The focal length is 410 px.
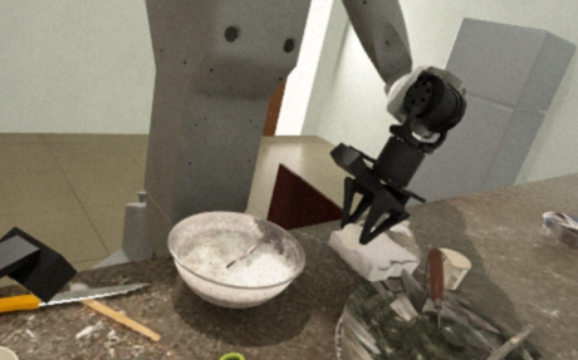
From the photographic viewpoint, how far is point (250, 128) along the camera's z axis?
827 millimetres

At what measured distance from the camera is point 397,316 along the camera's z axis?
19.83 inches

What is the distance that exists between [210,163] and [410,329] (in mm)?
496

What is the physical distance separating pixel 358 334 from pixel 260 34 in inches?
19.41

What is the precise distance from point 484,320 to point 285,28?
54.8cm

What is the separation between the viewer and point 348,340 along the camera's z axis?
0.425 m

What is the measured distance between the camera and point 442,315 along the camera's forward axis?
480mm

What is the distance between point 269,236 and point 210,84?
296 mm

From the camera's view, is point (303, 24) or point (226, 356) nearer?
point (226, 356)

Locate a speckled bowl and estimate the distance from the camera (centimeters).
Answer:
(210, 291), 47.7 centimeters

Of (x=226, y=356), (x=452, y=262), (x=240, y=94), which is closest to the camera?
(x=226, y=356)

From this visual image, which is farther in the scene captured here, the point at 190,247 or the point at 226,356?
the point at 190,247

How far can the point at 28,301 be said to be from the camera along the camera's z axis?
0.439 metres

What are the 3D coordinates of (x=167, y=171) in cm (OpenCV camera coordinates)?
(-23.8, -1.7, 79.7)

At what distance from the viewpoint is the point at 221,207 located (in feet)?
2.852

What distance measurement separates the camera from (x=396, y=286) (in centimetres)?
54.7

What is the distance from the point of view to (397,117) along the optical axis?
61.6 cm

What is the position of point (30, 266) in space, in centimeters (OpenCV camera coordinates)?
(-14.9, 5.0, 23.5)
